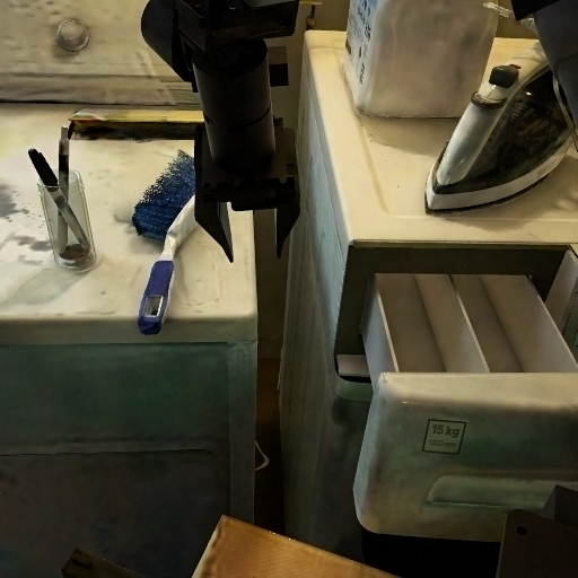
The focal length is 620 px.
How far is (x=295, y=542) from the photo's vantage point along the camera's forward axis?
0.559 meters

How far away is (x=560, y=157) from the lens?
28.94 inches

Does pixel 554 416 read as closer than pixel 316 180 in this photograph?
Yes

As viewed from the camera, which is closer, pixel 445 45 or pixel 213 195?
pixel 213 195

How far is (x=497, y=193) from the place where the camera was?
66.8cm

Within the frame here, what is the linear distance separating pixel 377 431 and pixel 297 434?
0.696m

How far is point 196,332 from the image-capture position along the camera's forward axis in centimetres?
64.4

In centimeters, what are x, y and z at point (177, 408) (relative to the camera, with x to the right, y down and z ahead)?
(-12.8, 13.7, 71.6)

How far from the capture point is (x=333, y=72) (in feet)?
3.131

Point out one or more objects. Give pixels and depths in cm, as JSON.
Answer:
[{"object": "click pen", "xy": [64, 174], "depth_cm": 64.9}, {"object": "knob", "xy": [68, 29], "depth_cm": 95.8}, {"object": "marker", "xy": [42, 166], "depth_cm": 61.2}, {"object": "yellow rectangular block", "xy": [87, 115], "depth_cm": 93.1}, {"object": "clear jar", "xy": [68, 228], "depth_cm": 65.4}]

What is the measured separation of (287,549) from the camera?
55.3cm

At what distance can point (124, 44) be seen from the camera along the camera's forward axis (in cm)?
98.4

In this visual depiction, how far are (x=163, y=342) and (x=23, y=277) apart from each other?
0.172 metres

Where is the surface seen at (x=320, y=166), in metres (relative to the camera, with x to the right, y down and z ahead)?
(0.043, -0.169, 0.855)

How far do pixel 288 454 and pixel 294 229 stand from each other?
510 millimetres

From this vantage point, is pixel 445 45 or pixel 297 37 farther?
pixel 297 37

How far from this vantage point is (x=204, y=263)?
702 millimetres

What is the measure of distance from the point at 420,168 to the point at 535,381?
33.7 centimetres
